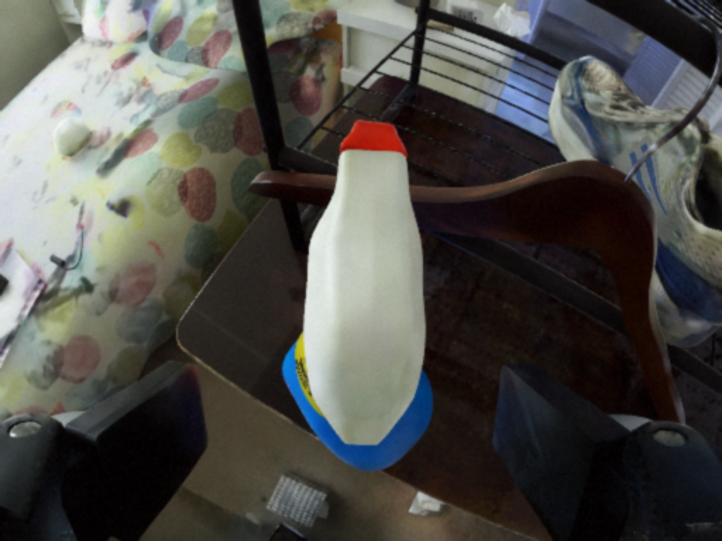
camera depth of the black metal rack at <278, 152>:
25.7 cm.
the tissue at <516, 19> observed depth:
76.4 cm.
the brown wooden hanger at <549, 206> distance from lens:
15.7 cm.
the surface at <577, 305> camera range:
21.5 cm.
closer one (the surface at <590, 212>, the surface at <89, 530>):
The surface at <89, 530>.
